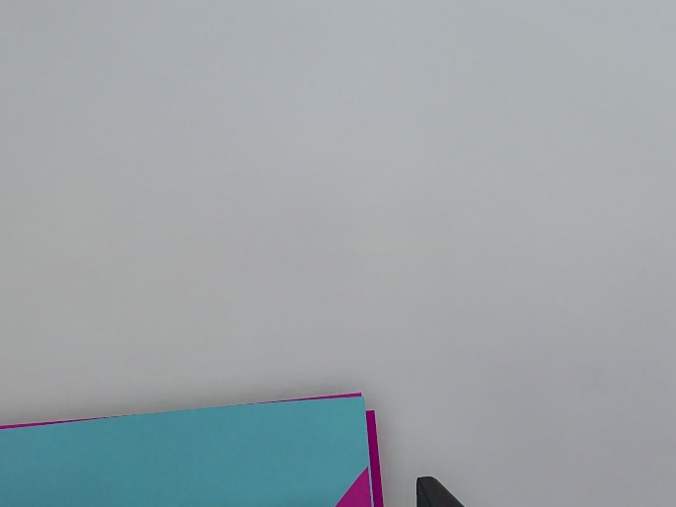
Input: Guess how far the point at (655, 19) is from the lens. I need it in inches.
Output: 9.6
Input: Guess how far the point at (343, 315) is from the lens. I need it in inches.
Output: 6.8
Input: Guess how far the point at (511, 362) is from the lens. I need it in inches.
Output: 6.4
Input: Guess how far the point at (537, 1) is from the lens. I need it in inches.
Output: 10.0
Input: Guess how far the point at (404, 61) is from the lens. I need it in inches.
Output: 9.2
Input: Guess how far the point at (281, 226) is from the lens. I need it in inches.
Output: 7.5
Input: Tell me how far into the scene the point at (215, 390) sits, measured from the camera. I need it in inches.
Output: 6.3
